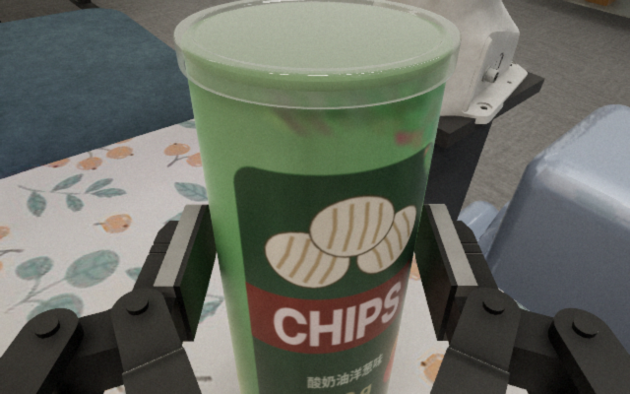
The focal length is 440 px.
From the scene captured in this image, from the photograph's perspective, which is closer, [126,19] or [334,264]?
[334,264]

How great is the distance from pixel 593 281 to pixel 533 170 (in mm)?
121

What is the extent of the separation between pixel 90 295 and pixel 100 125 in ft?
0.711

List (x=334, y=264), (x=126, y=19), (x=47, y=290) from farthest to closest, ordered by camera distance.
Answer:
(x=126, y=19)
(x=47, y=290)
(x=334, y=264)

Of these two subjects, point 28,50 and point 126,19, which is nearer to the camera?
point 28,50

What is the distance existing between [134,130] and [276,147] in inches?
15.37

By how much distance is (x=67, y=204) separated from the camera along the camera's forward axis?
1.159 feet

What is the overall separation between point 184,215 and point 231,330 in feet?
0.157

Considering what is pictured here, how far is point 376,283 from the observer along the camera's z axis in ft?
0.402

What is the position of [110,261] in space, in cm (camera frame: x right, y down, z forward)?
(-14.4, 4.6, 31.1)

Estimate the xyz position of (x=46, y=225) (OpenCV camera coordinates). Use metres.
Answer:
(-0.204, 0.021, 0.335)

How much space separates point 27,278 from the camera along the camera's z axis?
11.70 inches

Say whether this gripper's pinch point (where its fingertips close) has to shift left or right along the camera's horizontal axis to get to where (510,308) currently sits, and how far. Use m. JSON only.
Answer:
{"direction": "right", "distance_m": 0.045}

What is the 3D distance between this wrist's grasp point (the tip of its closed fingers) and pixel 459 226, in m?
0.045

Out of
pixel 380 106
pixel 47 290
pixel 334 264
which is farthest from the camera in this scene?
pixel 47 290

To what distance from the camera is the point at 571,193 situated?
409 millimetres

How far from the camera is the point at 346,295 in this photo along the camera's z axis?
0.395ft

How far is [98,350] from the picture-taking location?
99mm

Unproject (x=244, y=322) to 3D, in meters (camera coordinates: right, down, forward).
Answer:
(-0.022, 0.039, 0.138)

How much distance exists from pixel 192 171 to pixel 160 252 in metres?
0.278

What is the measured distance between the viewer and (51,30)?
620 mm

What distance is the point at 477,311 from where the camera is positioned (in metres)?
0.102

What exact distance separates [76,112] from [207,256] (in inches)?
15.79

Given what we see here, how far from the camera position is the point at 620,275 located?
40.4cm

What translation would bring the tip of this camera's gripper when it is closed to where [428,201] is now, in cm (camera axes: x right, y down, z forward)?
(13.6, -0.4, 38.3)

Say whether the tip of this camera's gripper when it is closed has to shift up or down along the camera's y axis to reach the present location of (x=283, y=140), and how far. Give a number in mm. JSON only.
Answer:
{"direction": "up", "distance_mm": 21}

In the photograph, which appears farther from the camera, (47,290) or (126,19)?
(126,19)
